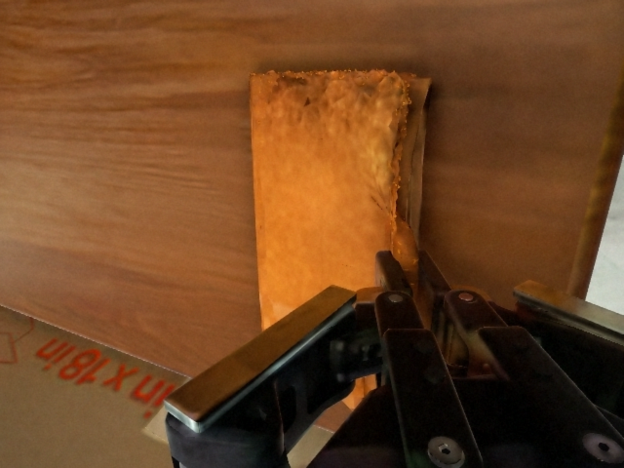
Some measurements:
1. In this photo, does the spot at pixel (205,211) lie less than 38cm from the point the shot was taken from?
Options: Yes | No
Yes
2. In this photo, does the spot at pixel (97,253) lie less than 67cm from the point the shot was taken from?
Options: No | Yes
Yes
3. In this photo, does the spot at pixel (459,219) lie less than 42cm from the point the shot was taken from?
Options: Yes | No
Yes
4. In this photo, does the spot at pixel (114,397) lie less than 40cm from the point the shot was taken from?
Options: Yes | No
Yes
